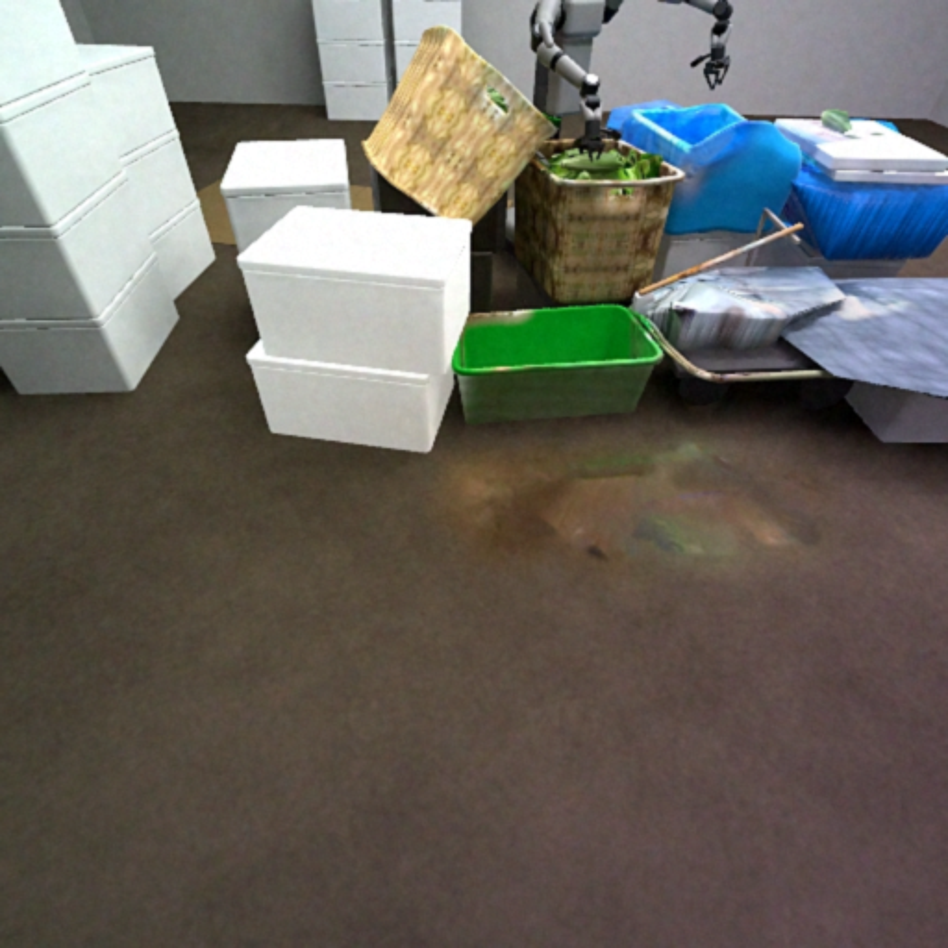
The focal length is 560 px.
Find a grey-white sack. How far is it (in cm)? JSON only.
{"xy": [704, 324], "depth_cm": 184.6}
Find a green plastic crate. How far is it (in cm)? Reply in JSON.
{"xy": [608, 367], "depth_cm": 182.6}
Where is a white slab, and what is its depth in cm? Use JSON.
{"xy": [819, 141], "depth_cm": 213.0}
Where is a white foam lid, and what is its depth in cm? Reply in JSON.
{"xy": [915, 178], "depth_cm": 201.0}
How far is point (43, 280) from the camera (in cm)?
175.5
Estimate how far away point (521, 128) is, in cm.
184.8
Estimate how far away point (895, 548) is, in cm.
158.4
